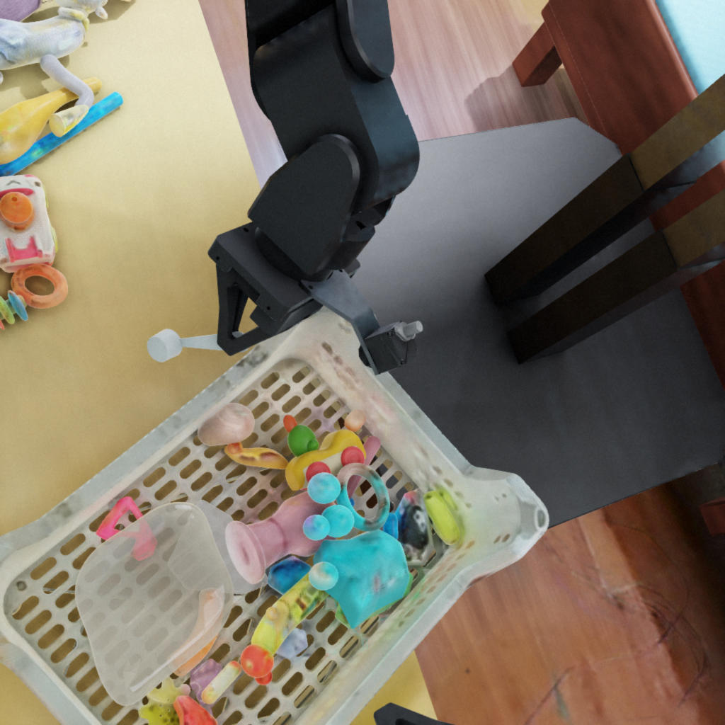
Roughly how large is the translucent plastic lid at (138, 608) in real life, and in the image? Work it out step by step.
Actual span ≈ 12.0 cm
Opposite edges: (89, 642), (220, 555)
Span in the image = sqrt((220 - 89)^2 + (642 - 555)^2) = 157 px
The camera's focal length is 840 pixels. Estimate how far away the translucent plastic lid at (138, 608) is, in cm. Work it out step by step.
Distance = focal length * actual span / span in the image = 840 * 12.0 / 157 = 64.2 cm
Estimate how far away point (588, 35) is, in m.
1.455
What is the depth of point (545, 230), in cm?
108.7
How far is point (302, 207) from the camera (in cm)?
49.4
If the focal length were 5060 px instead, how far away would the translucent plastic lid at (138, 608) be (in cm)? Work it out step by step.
Distance = focal length * actual span / span in the image = 5060 * 12.0 / 157 = 386.8 cm
